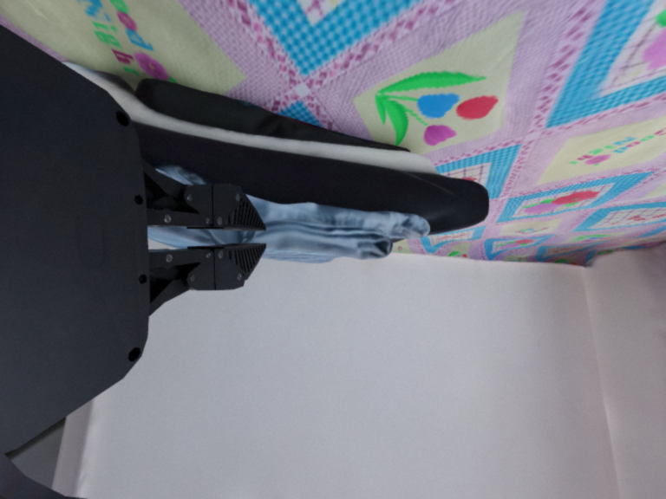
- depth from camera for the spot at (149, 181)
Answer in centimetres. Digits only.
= 9.7
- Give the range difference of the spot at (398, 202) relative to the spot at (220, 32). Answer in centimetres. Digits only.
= 8.4
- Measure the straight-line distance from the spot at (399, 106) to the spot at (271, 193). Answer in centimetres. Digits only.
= 18.9
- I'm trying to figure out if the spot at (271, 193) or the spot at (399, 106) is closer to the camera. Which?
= spot at (271, 193)
